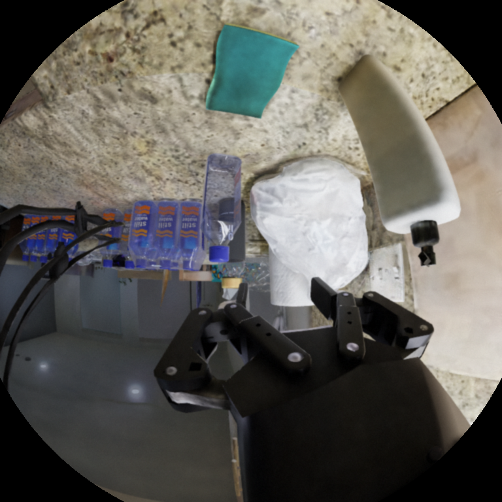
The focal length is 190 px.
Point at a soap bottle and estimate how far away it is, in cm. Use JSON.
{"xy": [392, 133], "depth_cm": 10.2}
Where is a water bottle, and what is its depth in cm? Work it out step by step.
Position in the image: (223, 229)
Opposite edges: (202, 206), (240, 209)
Size in the image = sqrt((240 - 202)^2 + (209 - 206)^2) = 38 px
Real size: about 5.8 cm
Depth = focal length * real size / size in the image = 190 * 5.8 / 38 = 29.0 cm
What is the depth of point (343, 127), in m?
0.221
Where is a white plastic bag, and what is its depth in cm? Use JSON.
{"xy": [308, 217], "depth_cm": 30.9}
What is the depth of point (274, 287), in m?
0.522
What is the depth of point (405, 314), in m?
0.083
